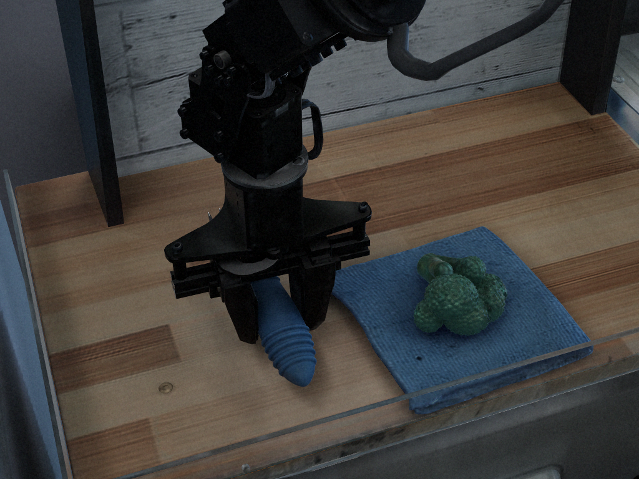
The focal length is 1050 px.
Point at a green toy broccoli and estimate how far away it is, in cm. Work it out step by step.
Pixel: (458, 305)
Edge pixels: (424, 292), (506, 298)
Span in the image = √((506 - 424)² + (298 - 292)²) = 82 px
Actual span ≈ 4.4 cm
Depth = focal length × actual span / span in the image = 1050 × 4.4 / 82 = 56.3 cm
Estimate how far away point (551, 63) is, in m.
0.740
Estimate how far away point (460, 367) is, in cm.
54.0
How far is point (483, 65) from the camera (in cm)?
72.1
